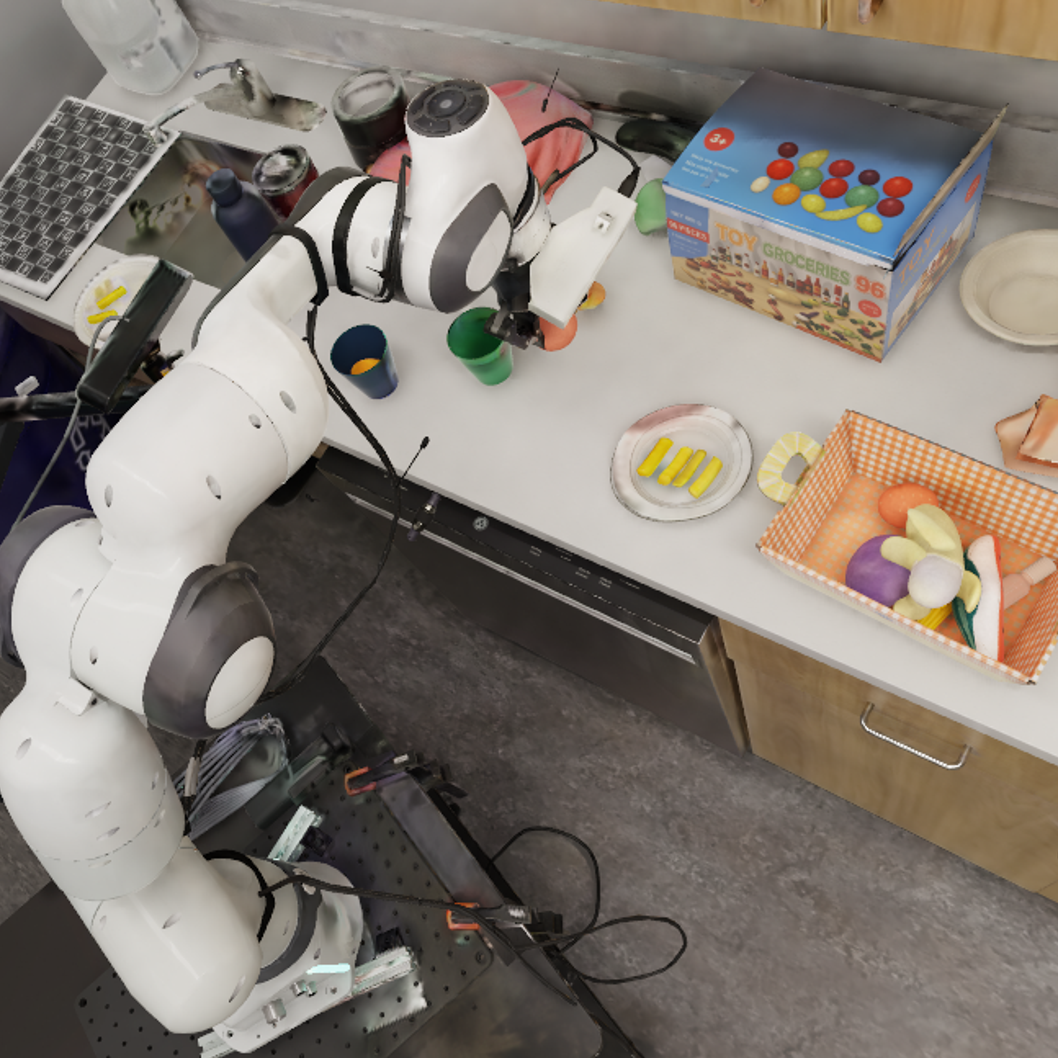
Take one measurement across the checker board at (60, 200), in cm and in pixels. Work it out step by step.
True size ≈ 38.1 cm
Endpoints: (1, 281), (124, 113)
Size in pixels = sqrt((124 - 1)^2 + (281 - 113)^2) = 208 px
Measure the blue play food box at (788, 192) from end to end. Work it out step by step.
True size ≈ 34.8 cm
Endpoints: (675, 163), (971, 240)
Size in pixels = sqrt((971 - 675)^2 + (240 - 163)^2) = 306 px
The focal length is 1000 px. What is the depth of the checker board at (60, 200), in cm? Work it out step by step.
Distance = focal length * true size / size in pixels = 1000 * 38.1 / 208 = 183.2 cm
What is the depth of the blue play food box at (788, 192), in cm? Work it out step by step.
Distance = focal length * true size / size in pixels = 1000 * 34.8 / 306 = 113.7 cm
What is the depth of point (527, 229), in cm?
90.0
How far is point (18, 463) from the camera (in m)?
2.08
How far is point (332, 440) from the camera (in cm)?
135.8
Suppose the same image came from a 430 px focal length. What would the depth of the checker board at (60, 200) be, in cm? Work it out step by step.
Distance = focal length * true size / size in pixels = 430 * 38.1 / 208 = 78.8 cm
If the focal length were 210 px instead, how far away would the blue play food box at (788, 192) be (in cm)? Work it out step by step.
Distance = focal length * true size / size in pixels = 210 * 34.8 / 306 = 23.9 cm
